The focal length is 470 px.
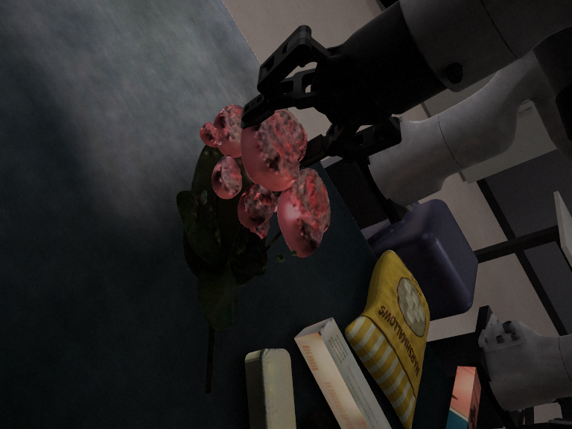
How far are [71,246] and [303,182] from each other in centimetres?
21.5

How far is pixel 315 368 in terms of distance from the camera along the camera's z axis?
0.554 m

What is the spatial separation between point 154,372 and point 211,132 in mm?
221

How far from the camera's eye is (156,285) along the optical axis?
0.437 m

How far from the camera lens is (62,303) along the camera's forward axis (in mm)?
365

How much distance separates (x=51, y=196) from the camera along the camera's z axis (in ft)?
1.277

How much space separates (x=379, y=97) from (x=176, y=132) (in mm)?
264

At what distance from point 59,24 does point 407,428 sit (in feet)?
2.129

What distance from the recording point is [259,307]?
531mm

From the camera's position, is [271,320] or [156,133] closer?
[156,133]

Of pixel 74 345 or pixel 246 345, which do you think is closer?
pixel 74 345

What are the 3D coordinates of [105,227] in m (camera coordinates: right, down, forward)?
(-0.161, 0.012, 0.418)

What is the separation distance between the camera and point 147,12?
1.858 ft

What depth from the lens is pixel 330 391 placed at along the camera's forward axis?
553mm

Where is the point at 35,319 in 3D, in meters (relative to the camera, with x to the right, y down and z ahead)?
(-0.185, 0.077, 0.346)

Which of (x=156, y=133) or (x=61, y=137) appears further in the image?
(x=156, y=133)

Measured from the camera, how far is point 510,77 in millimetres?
726
